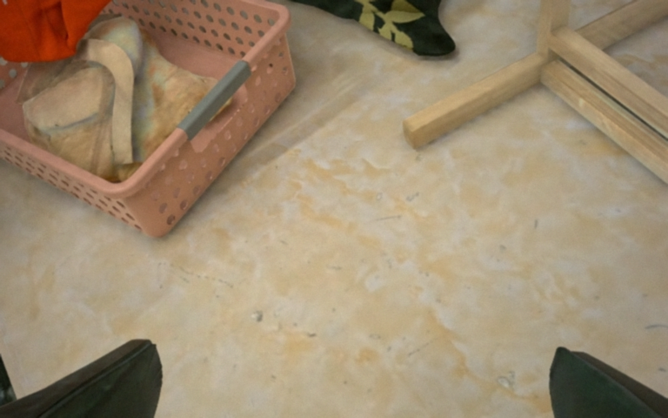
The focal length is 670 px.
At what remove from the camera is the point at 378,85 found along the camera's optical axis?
1.915ft

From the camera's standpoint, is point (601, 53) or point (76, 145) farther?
point (76, 145)

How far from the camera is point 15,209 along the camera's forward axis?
569 mm

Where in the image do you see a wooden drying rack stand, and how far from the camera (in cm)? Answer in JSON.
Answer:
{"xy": [648, 145], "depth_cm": 47.3}

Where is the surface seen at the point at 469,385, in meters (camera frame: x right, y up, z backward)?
(0.083, -0.109, -0.412)

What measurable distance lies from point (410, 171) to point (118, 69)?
264 millimetres

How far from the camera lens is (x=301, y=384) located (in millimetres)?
431

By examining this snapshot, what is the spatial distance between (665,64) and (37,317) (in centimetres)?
53.0

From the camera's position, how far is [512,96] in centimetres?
54.6

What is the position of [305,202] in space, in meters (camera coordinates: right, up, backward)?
(-0.022, 0.005, -0.520)

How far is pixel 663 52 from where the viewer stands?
0.550 m

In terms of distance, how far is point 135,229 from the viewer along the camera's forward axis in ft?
1.748

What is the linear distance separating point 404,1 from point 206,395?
0.369m

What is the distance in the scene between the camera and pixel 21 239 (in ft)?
1.795

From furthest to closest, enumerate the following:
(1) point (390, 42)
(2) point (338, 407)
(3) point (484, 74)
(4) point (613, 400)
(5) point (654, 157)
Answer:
1. (1) point (390, 42)
2. (3) point (484, 74)
3. (5) point (654, 157)
4. (2) point (338, 407)
5. (4) point (613, 400)

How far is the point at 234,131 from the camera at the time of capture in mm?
543

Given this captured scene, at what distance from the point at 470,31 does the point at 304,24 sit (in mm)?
160

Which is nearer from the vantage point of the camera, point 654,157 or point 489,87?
point 654,157
